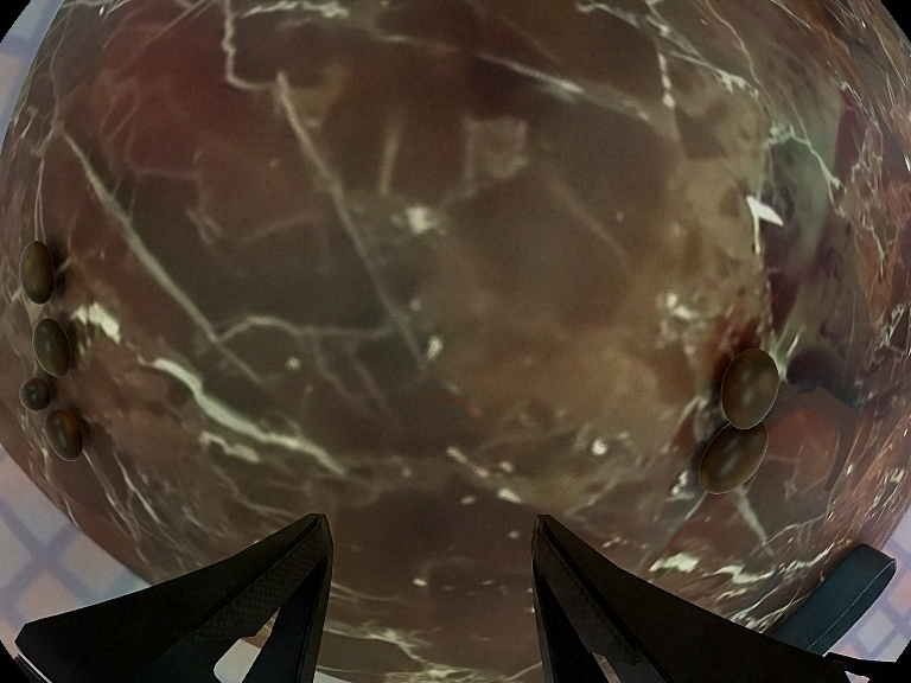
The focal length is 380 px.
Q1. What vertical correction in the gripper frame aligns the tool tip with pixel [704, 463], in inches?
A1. 0.7 in down

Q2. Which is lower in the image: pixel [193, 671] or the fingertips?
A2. pixel [193, 671]

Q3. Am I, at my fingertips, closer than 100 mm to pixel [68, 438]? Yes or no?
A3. no

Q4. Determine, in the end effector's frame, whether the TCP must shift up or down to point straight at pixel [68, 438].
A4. down

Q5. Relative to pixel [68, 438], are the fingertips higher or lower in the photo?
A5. lower

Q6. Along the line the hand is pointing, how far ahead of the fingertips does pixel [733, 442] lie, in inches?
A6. 1.9 in

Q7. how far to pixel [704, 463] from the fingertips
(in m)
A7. 0.137 m

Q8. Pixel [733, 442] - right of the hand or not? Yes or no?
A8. yes

